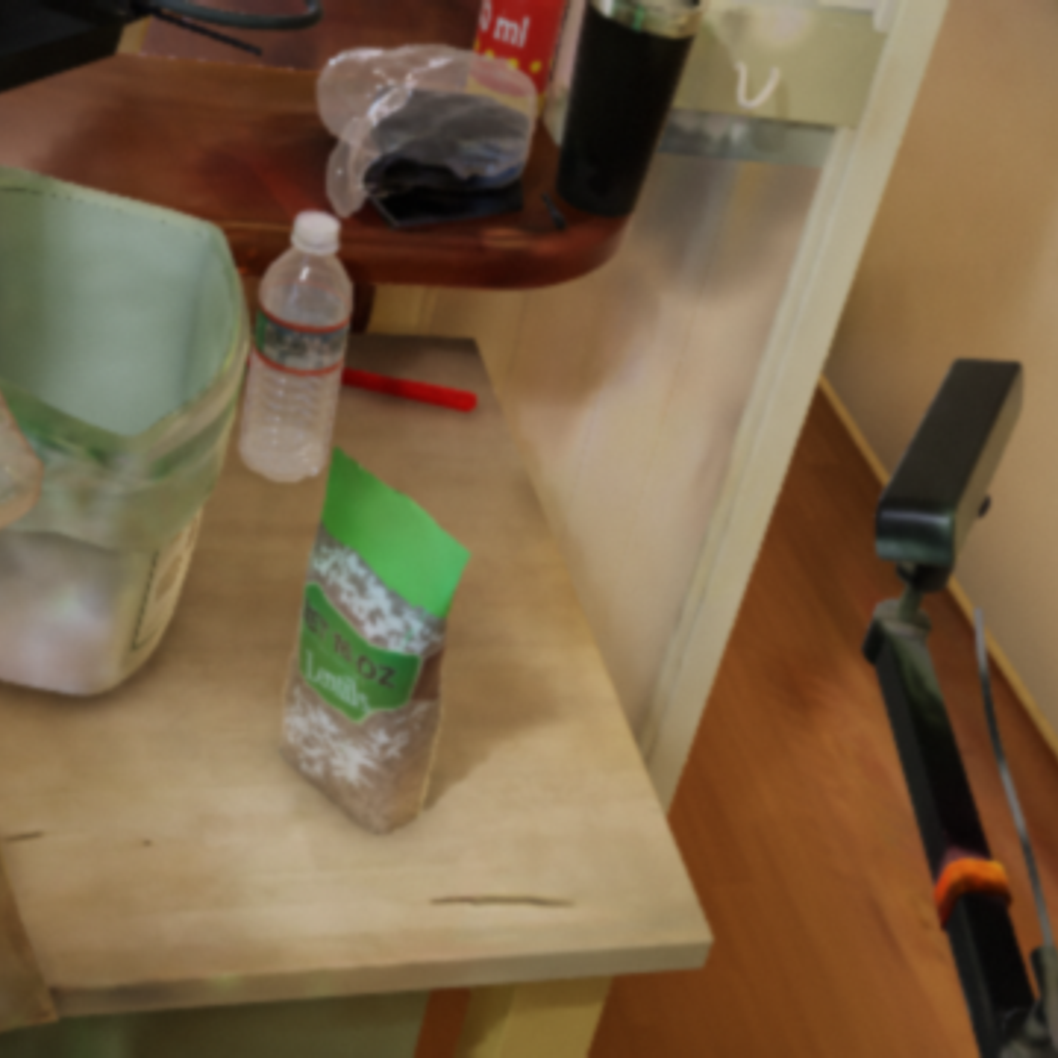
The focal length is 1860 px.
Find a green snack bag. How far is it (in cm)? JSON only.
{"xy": [398, 601], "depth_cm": 98.0}
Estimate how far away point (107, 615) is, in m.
1.057
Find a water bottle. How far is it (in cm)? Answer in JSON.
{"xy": [304, 386], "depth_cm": 127.6}
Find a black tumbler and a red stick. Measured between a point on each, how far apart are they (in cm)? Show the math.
Black tumbler: at (603, 154), depth ≈ 140.6 cm
Red stick: at (351, 374), depth ≈ 144.6 cm
Difference across the image ≈ 25.6 cm
Depth difference = 144.6 − 140.6 = 4.0 cm
Distance = √(difference across the image² + depth difference²) = √(25.6² + 4.0²) = 25.9 cm
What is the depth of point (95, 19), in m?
0.604
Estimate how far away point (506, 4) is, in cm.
147.1
